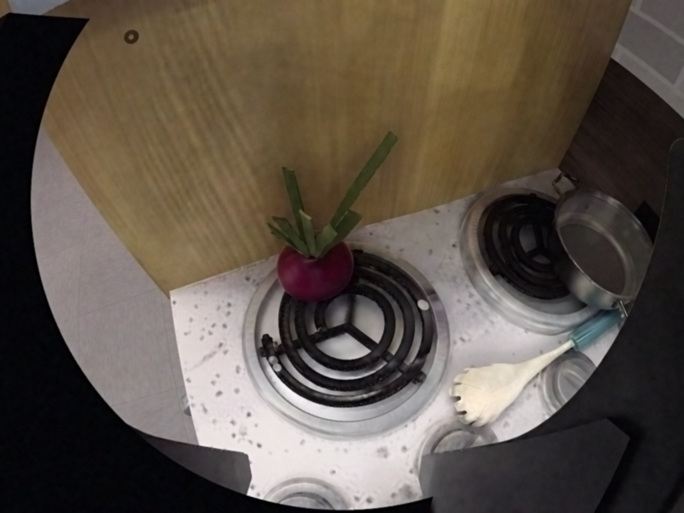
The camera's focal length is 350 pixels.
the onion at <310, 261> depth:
20.6 centimetres.
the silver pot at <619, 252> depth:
23.5 centimetres.
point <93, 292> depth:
91.2 centimetres.
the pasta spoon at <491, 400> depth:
17.6 centimetres.
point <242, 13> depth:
11.7 centimetres.
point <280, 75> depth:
14.8 centimetres.
